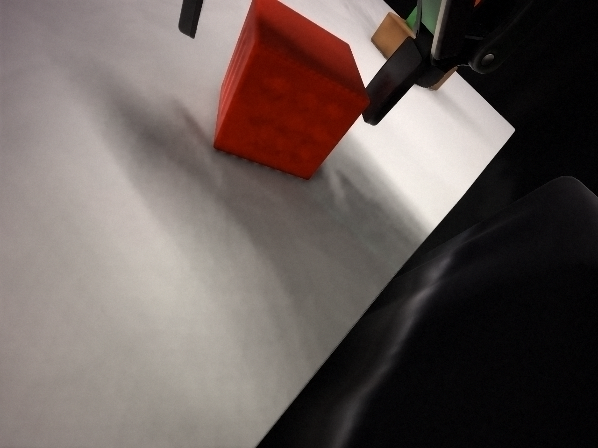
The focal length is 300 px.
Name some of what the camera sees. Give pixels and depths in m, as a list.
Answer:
- red cube [316,96]: 0.126 m

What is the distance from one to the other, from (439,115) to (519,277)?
0.27m

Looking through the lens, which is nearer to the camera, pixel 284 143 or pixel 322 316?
pixel 322 316

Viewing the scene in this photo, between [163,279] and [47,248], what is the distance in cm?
3.3

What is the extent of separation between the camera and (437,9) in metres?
0.11

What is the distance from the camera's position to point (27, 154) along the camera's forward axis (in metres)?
0.10

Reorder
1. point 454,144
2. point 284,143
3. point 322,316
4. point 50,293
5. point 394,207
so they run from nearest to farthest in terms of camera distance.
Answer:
point 50,293 < point 322,316 < point 284,143 < point 394,207 < point 454,144

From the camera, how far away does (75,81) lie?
0.13 metres

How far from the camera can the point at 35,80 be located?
0.12 meters

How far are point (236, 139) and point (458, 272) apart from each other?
8.19 inches

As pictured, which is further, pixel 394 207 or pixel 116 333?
pixel 394 207

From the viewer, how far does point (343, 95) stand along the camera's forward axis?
0.414 feet

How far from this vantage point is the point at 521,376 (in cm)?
11.1

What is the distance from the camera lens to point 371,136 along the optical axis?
241 millimetres

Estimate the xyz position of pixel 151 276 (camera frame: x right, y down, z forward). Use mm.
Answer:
(-48, 17, 98)

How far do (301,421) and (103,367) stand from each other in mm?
161

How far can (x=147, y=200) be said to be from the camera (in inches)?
4.44

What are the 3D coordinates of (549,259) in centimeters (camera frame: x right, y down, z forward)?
(14.0, 2.0, 16.7)
